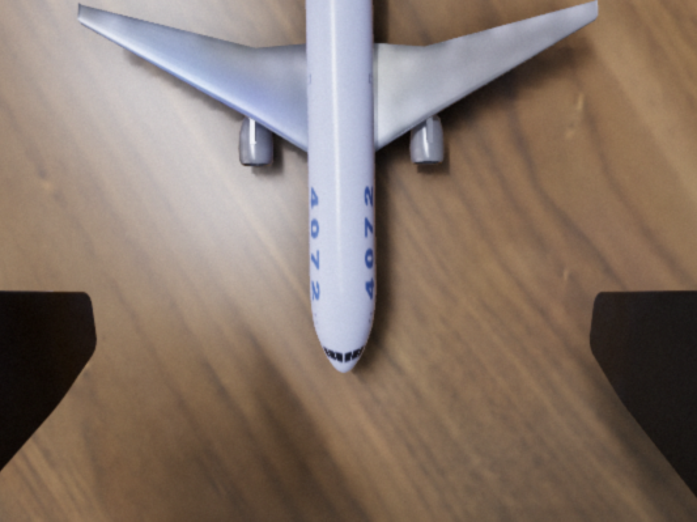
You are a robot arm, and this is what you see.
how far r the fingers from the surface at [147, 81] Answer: I'd put it at 0.099 m.
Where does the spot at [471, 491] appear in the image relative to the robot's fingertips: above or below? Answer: In the image, the spot at [471, 491] is below the robot's fingertips.
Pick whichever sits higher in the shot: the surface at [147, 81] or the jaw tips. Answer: The surface at [147, 81] is higher in the shot.
